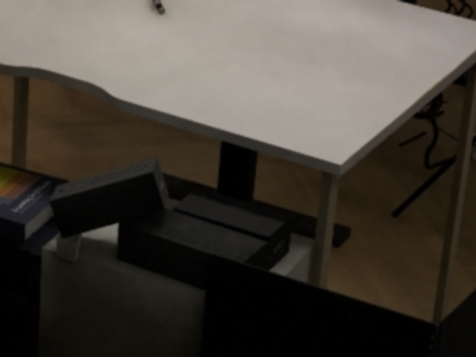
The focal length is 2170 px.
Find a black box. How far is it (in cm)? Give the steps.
Pixel: (83, 198)
Edges: (54, 213), (164, 182)
Size in the image = sqrt((164 - 54)^2 + (213 - 182)^2) = 114 px
Real size: about 20.9 cm
Depth = focal length * real size / size in the image = 2170 * 20.9 / 114 = 397.8 cm
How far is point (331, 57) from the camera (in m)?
4.35
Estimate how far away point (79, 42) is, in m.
4.35
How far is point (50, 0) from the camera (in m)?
4.53
